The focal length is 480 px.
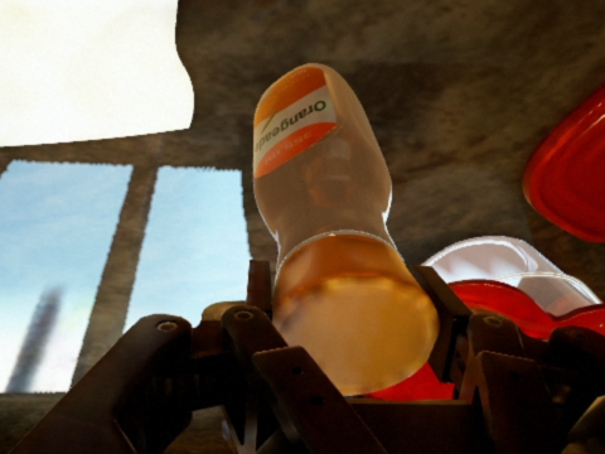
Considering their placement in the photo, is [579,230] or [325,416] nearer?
[325,416]

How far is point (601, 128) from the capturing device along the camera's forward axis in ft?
1.252

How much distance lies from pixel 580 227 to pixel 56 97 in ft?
1.453

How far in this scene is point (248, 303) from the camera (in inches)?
5.16

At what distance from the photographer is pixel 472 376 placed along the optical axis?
0.110 meters

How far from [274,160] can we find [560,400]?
0.126m

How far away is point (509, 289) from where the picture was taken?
35.3 centimetres

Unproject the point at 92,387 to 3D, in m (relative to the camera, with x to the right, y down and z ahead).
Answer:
(-0.039, 0.030, 0.088)

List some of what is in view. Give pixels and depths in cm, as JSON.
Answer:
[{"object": "bottle", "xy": [343, 175], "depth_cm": 18.1}]

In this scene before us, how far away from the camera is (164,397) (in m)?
0.112

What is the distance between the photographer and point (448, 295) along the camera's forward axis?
0.146 m

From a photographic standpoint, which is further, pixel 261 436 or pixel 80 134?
pixel 80 134

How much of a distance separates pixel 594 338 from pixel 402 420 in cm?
6.1

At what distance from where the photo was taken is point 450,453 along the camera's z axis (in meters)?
0.085

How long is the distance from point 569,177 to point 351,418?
0.400 metres

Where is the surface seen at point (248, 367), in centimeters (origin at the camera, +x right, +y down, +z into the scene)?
(-1.1, 2.9, 10.0)

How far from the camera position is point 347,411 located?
0.273ft

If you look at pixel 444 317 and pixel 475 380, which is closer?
pixel 475 380
